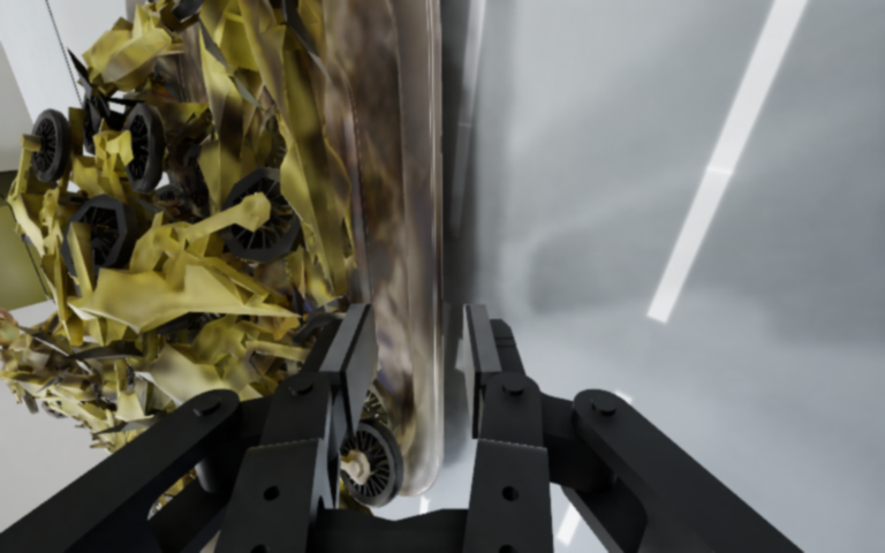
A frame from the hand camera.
### Within 2 cm, is the end effector aimed at point 414,212? Return a boolean.
False

### Give the lateral move that would center the gripper on point 241,27. Report lengths in cm.
My estimate is 5.8 cm left.

### Must the jaws be moved left so they line up with point 38,191? Return a boolean.
True

### Report the distance point 38,191 lies ahead of the fingertips along the gripper's heading. Report lengths in cm.
11.4 cm or so.

### I'd like the distance from the camera to point 241,27. Report lengths in cm.
I'd estimate 13.3 cm.

